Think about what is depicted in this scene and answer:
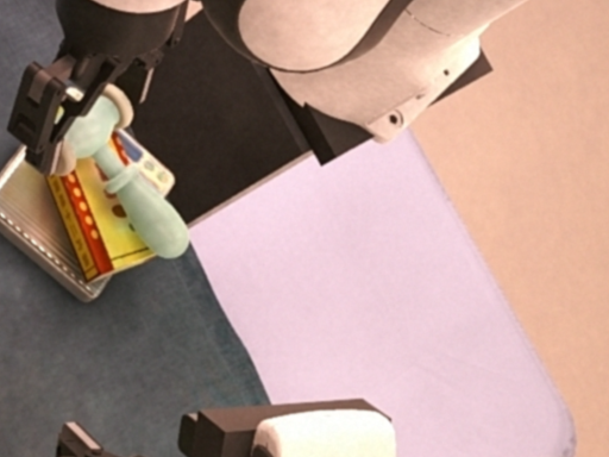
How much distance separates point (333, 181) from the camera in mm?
1809

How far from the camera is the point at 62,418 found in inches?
43.50

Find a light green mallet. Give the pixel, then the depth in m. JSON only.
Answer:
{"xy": [161, 214], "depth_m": 1.111}

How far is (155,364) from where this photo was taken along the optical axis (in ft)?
3.799

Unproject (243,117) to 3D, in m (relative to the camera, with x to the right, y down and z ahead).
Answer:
(-0.049, -0.089, 1.325)

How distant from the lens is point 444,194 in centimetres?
189.8

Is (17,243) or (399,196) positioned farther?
(399,196)

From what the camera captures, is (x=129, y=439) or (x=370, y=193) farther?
(x=370, y=193)

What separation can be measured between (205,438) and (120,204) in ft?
1.368

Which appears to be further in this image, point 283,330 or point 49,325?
point 283,330

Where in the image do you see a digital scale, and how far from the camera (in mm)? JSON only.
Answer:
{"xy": [36, 221], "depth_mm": 1118}

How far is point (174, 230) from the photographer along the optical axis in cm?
111.4

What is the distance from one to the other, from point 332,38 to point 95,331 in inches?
14.61

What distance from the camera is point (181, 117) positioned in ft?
4.528

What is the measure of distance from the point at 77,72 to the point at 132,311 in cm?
21.5

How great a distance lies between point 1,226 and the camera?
111.2 centimetres

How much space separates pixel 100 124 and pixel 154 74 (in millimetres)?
288

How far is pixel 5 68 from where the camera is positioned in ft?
3.814

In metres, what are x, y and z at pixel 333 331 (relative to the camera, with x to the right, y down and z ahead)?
(0.031, 0.109, 1.747)
